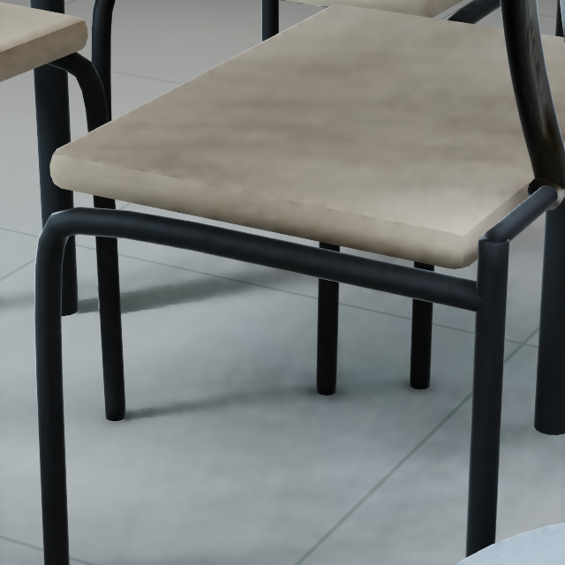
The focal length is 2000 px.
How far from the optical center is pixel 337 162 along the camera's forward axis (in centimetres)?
153.6

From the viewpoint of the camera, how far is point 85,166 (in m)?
1.555

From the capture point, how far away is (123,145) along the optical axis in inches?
61.96

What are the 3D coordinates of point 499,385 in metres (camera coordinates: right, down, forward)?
(0.155, 0.073, 1.430)

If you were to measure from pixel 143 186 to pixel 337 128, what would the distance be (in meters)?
0.177

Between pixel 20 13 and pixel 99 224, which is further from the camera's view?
pixel 20 13

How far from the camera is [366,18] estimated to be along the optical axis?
1.899 m

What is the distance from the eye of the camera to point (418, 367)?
213.3 cm

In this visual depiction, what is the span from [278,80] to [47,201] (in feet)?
1.989

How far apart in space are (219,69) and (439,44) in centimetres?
21.1

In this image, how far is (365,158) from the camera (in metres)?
1.545

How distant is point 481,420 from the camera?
143.9 centimetres

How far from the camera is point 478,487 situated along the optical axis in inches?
57.52

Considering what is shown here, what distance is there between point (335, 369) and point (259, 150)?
1.961 ft

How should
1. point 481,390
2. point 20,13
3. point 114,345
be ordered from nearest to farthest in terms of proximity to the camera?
point 481,390 → point 20,13 → point 114,345

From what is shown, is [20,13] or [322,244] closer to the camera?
[20,13]

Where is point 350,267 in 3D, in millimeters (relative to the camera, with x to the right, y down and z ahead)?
(49, -11, 1449)
